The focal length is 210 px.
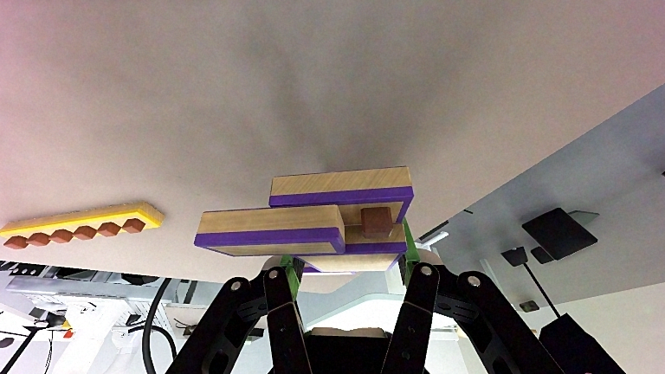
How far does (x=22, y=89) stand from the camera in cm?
14.3

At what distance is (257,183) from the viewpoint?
0.22 m

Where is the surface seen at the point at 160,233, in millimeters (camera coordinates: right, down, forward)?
(-236, 64, 287)

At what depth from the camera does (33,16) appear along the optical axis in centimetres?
11.5

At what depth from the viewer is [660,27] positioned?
0.419ft

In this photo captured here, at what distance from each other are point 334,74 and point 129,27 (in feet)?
0.40

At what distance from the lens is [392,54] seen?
134 millimetres

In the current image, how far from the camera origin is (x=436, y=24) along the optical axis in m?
0.12

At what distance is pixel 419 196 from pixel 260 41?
21.3 centimetres

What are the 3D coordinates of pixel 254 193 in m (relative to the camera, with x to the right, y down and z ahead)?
(-0.087, 0.007, 0.231)

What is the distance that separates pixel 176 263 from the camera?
0.36m

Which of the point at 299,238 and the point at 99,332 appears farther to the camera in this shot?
the point at 99,332

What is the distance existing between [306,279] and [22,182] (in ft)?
1.31

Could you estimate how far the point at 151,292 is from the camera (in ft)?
3.46

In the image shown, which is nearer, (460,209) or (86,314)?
(460,209)

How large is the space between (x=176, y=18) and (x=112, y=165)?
0.524 feet

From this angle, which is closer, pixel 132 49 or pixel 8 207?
pixel 132 49
